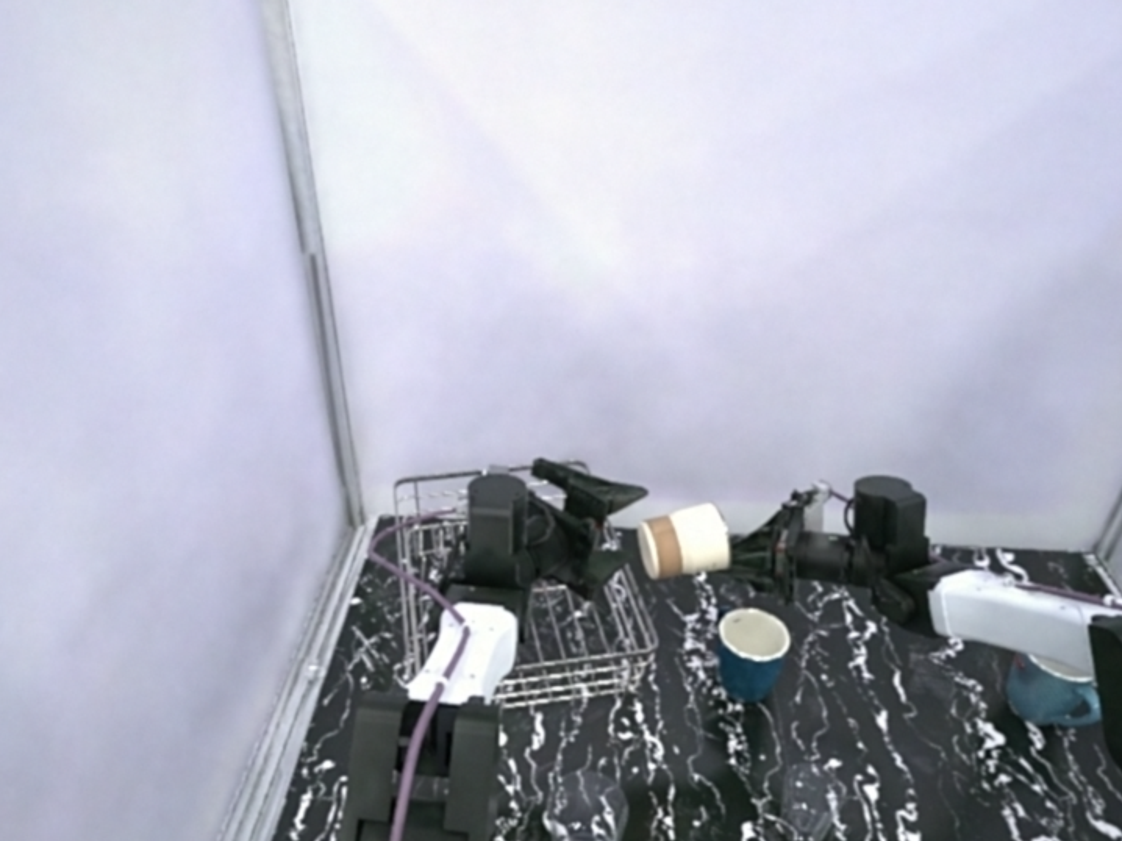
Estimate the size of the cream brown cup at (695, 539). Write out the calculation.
Actual size ≈ 10.5 cm
Endpoints: (640, 550), (728, 533)
Apparent size = √((728 − 640)² + (550 − 533)²) = 90 px
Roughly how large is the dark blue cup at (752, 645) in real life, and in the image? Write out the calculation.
Actual size ≈ 11.5 cm
Endpoints: (752, 609), (752, 701)
Apparent size = 701 − 609 = 92 px
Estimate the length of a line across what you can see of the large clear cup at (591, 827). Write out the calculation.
Actual size ≈ 7.5 cm
Endpoints: (548, 817), (621, 835)
Apparent size = √((621 − 548)² + (835 − 817)²) = 75 px
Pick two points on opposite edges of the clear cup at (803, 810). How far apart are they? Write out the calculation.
Actual size ≈ 8.8 cm
Endpoints: (789, 839), (825, 768)
Apparent size = √((825 − 789)² + (839 − 768)²) = 80 px
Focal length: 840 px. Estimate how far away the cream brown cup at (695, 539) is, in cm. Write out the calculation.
Distance from the camera = focal length × actual size ÷ apparent size = 840 × 10.5 ÷ 90 = 98.0 cm
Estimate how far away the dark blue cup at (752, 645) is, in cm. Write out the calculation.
Distance from the camera = focal length × actual size ÷ apparent size = 840 × 11.5 ÷ 92 = 105.0 cm
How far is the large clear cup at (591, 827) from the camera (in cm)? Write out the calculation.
Distance from the camera = focal length × actual size ÷ apparent size = 840 × 7.5 ÷ 75 = 84.0 cm
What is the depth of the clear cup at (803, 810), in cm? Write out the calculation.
Distance from the camera = focal length × actual size ÷ apparent size = 840 × 8.8 ÷ 80 = 92.4 cm
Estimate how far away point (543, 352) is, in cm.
126.6
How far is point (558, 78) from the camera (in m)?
1.05
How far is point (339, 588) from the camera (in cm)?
132.9
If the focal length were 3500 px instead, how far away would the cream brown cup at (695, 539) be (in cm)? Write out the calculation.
Distance from the camera = focal length × actual size ÷ apparent size = 3500 × 10.5 ÷ 90 = 408.3 cm
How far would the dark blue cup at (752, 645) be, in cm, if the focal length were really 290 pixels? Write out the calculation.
Distance from the camera = focal length × actual size ÷ apparent size = 290 × 11.5 ÷ 92 = 36.2 cm
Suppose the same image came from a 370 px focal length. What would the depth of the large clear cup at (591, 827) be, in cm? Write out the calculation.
Distance from the camera = focal length × actual size ÷ apparent size = 370 × 7.5 ÷ 75 = 37.0 cm
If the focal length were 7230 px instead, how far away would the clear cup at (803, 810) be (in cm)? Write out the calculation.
Distance from the camera = focal length × actual size ÷ apparent size = 7230 × 8.8 ÷ 80 = 795.3 cm
